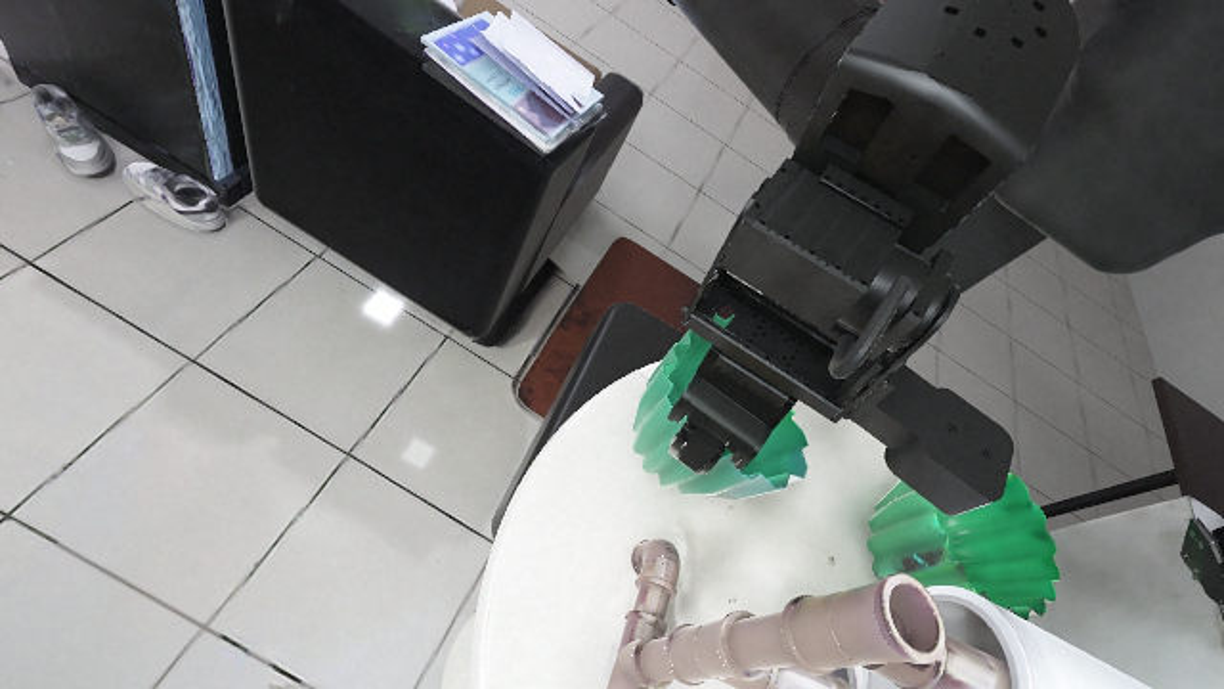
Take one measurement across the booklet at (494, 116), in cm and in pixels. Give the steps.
Actual size ≈ 26.4 cm
Edges: (423, 63), (545, 154)
Apparent size = √((545 − 423)² + (154 − 63)²) = 152 px
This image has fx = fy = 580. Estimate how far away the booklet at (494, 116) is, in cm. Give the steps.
Distance from the camera = focal length × actual size / apparent size = 580 × 26.4 / 152 = 100.7 cm
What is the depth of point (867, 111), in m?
0.240
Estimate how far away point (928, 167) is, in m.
0.242
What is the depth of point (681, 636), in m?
0.355
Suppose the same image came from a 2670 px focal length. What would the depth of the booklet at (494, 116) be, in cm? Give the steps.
Distance from the camera = focal length × actual size / apparent size = 2670 × 26.4 / 152 = 463.7 cm
